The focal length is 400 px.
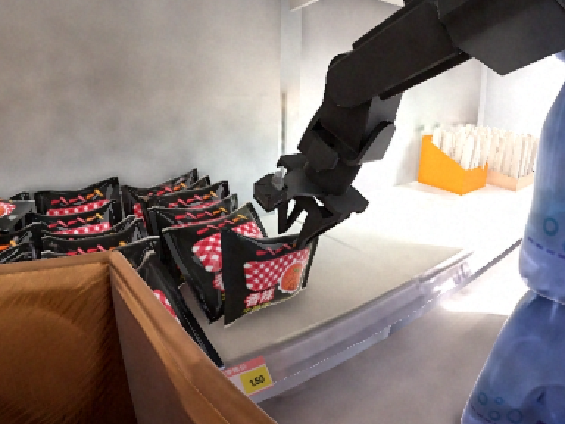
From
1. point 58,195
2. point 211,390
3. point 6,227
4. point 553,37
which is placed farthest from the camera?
point 58,195

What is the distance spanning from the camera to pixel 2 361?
0.194 meters

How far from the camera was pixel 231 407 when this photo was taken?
0.374ft

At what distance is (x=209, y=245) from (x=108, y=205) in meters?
0.163

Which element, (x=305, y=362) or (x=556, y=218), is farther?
(x=305, y=362)

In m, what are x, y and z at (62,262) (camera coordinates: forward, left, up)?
(0.205, 0.125, -0.032)

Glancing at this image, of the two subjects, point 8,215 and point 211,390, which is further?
point 8,215

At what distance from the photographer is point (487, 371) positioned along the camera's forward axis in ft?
1.373

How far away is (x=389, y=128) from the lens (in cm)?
38.7

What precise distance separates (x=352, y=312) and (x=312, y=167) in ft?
0.704

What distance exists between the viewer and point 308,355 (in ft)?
1.508

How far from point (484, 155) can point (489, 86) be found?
430mm

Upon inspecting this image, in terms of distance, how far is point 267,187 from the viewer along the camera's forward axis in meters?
0.379

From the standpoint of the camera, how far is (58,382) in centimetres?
22.1

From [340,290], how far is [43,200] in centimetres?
46.3

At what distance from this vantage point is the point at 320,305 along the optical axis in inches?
20.75

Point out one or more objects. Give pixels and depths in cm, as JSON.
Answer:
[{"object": "orange tray", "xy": [465, 164], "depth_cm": 100.5}]

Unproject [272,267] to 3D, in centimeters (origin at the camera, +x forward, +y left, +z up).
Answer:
(46.7, 1.1, -6.5)
